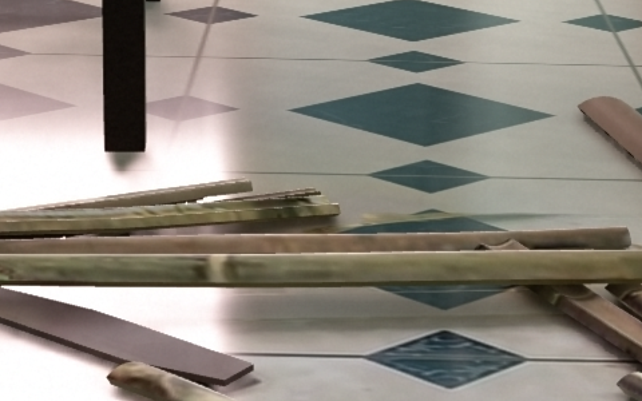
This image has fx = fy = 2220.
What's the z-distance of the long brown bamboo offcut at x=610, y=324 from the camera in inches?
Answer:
around 39.1 in
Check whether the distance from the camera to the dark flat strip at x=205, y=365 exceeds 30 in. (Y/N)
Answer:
Y
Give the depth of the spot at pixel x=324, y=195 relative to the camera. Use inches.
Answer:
around 46.5 in
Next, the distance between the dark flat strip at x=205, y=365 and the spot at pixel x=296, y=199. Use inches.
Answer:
around 9.7 in
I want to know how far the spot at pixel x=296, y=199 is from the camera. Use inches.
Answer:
around 46.2 in
